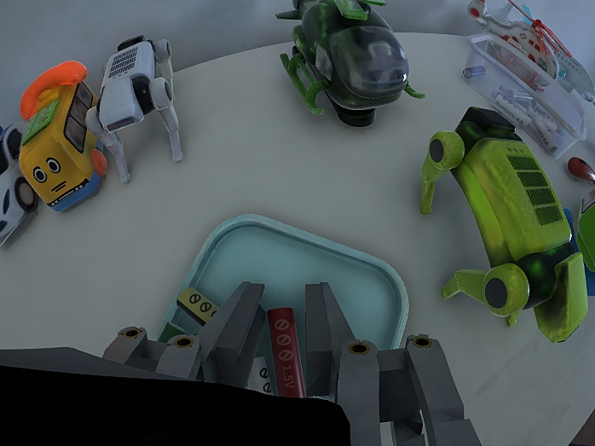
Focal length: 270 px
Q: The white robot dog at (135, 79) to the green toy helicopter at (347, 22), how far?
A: approx 15.2 centimetres
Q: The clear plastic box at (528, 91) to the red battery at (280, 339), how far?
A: approx 32.1 centimetres
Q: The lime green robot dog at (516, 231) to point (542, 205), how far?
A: approx 2.0 centimetres
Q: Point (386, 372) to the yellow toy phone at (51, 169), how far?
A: approx 24.2 centimetres
